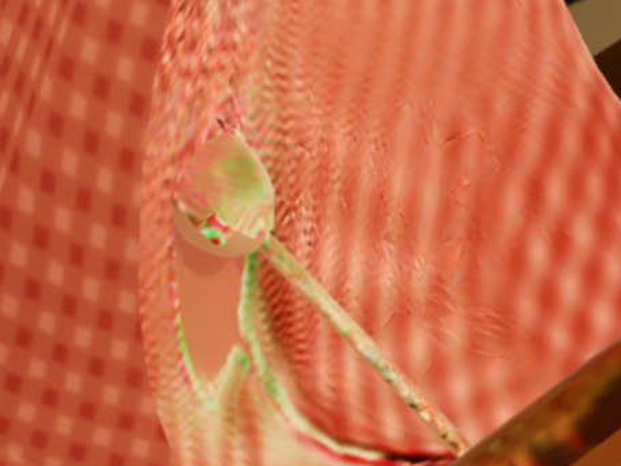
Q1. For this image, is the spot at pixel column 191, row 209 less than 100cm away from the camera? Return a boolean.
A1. True

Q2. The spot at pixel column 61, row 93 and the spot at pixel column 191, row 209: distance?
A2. 3.3cm

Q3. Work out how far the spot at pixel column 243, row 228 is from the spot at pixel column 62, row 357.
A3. 3.1cm

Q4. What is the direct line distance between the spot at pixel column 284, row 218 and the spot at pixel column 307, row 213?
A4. 0.5cm

